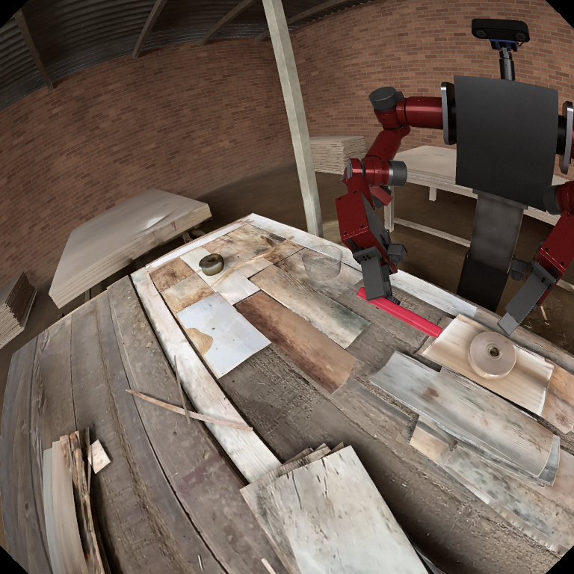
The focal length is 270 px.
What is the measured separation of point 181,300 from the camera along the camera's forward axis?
822mm

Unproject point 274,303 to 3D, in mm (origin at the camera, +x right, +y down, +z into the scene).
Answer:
(-34, 45, 739)

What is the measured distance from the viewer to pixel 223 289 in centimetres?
82.5

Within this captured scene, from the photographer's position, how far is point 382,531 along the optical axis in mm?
241

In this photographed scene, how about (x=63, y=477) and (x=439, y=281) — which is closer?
(x=63, y=477)

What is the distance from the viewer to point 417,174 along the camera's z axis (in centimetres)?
187.0

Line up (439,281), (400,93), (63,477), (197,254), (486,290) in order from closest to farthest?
(63,477)
(400,93)
(486,290)
(197,254)
(439,281)

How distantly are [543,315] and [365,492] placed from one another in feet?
6.505

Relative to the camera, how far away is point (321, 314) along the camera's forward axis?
0.669 meters

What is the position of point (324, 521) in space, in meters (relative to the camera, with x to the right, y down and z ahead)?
(0.054, 0.337, 0.275)

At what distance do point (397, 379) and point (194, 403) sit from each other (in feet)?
1.386

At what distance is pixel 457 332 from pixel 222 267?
75.2 centimetres

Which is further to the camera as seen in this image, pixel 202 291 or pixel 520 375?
pixel 202 291

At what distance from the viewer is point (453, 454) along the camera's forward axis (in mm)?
317

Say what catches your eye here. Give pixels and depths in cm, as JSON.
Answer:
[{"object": "red utility knife", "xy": [394, 308], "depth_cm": 34.4}, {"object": "tan veneer strip", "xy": [312, 304], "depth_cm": 70.4}, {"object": "brown streaked veneer", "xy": [302, 338], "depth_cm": 61.1}]

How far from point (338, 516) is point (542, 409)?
1.447ft

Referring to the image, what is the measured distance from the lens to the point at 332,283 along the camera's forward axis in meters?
0.766

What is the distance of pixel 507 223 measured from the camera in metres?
0.553
